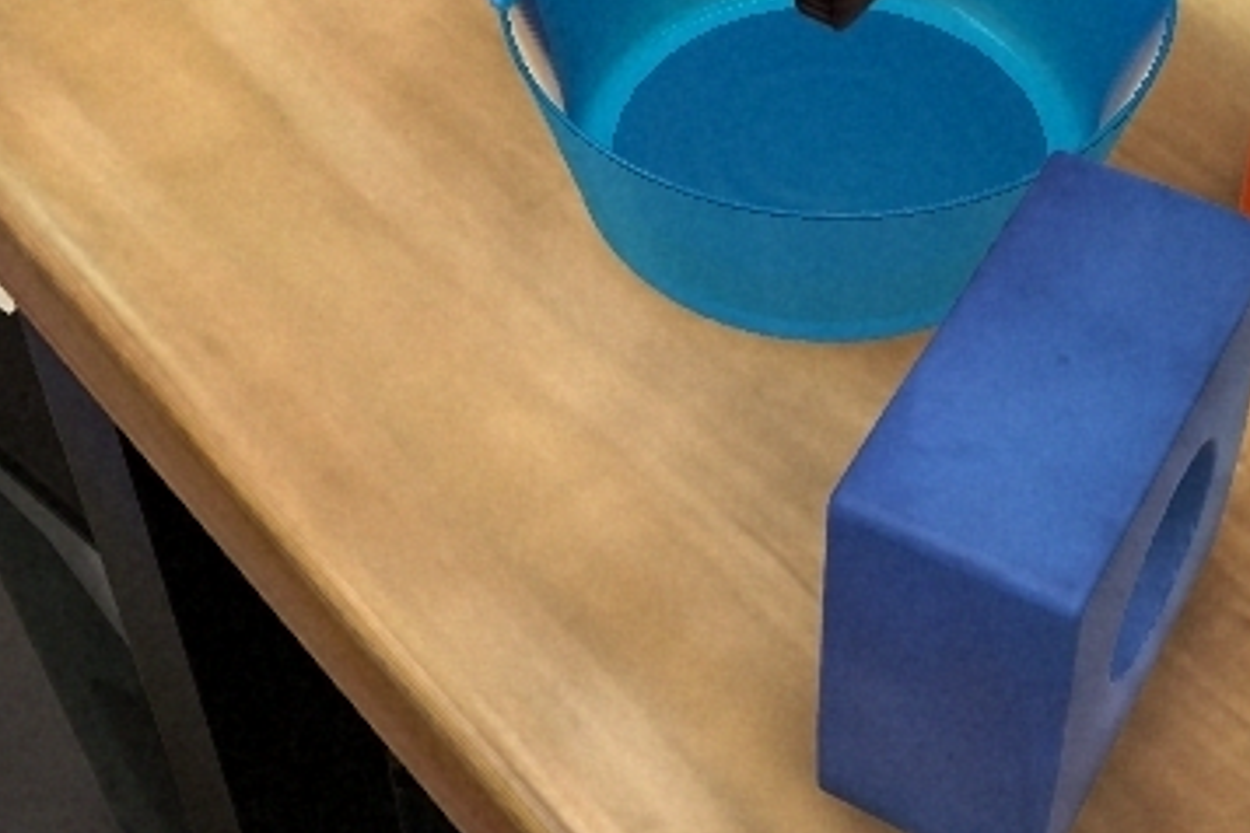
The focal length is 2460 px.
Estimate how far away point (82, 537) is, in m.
1.042
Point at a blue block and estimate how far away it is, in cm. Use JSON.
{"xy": [1069, 554], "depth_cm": 31.4}
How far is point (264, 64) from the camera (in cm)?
49.3
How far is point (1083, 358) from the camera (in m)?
0.336
